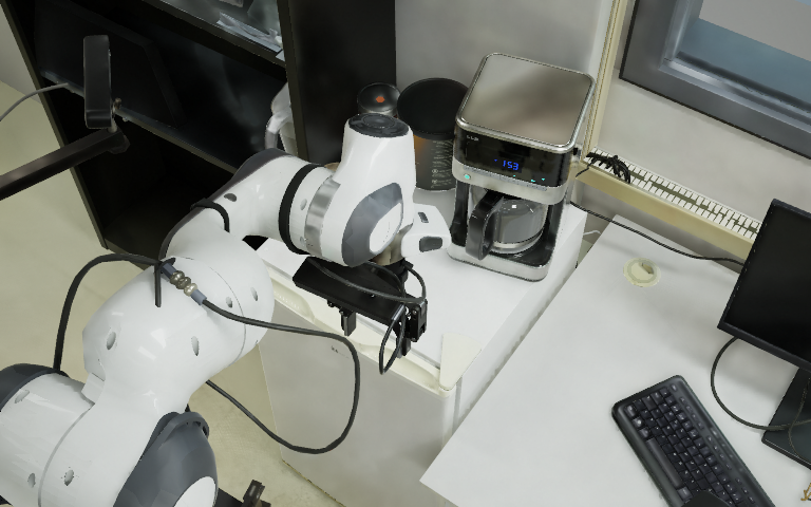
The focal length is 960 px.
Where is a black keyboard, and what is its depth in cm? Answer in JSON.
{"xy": [692, 461], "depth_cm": 172.1}
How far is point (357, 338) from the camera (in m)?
1.753
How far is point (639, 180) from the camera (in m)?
1.976
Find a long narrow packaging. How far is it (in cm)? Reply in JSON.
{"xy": [226, 20], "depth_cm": 180.5}
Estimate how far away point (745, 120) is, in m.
1.757
